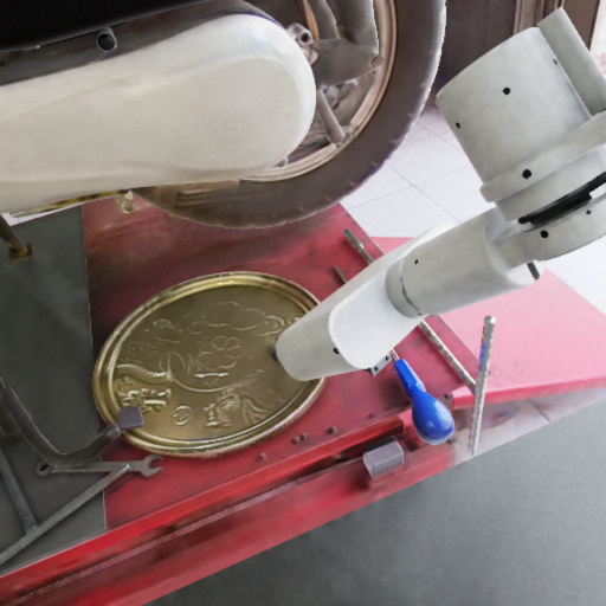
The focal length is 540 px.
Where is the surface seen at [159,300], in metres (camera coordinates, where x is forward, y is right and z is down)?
(0.686, -0.181, -0.004)

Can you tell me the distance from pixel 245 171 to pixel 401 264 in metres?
0.179

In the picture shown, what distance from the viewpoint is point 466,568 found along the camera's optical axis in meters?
0.445

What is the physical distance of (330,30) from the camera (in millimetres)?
564

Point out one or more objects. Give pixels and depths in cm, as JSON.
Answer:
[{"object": "metal wrench", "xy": [91, 466], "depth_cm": 51.9}, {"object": "blue handled screwdriver", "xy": [431, 412], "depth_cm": 48.9}]

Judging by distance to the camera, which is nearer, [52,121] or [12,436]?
[52,121]

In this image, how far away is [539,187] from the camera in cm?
26.5

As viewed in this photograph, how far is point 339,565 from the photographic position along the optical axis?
461 millimetres

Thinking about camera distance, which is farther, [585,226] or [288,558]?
[288,558]

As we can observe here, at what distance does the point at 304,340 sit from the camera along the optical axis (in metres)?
0.392

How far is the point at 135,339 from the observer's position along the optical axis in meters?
0.646

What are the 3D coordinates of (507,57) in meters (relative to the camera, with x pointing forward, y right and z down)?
(0.255, 0.096, -0.115)

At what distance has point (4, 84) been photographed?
40.6 cm

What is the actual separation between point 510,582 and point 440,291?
0.841ft

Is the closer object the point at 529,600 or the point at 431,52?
the point at 529,600

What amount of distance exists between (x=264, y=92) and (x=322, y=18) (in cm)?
17.4

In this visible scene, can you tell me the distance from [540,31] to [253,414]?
403mm

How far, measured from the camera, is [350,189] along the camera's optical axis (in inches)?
27.36
